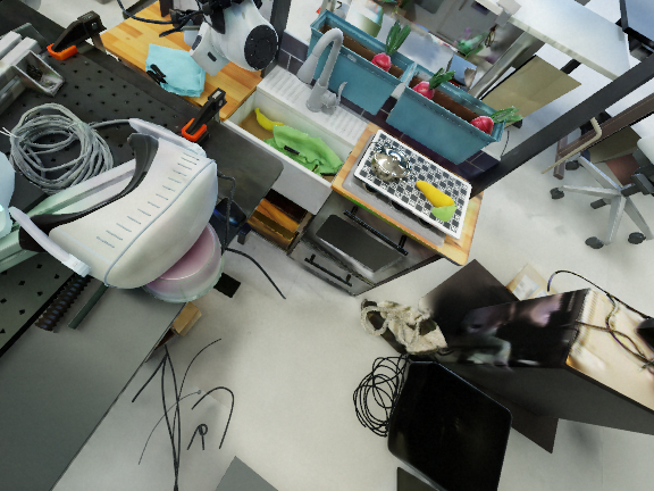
(1) Depth check: is the point at column 27, row 242 in front of the black case at column 422, row 438 from the camera's point of view?
Solution: yes
(2) In this picture, how far from the camera is the teal planter box at column 451, row 105, in centimetres? Roughly is fine. Write numbers in words.
Solution: seventy-eight centimetres
(3) Please determine how far apart the crumpled beige cloth at column 419, row 340 and the red radish at column 425, row 90 are. Use centimetres. Roughly is fine. Write numbers in words.
Solution: ninety-five centimetres
(4) Say the depth of the red radish at column 425, row 90. Use centimetres. Roughly is fine. Write numbers in words.
Solution: seventy-two centimetres
(5) Along the viewing direction, how far away is the crumpled beige cloth at column 419, row 340, in centimetres? Roughly is fine. Write numbers in words.
Solution: one hundred twenty-five centimetres
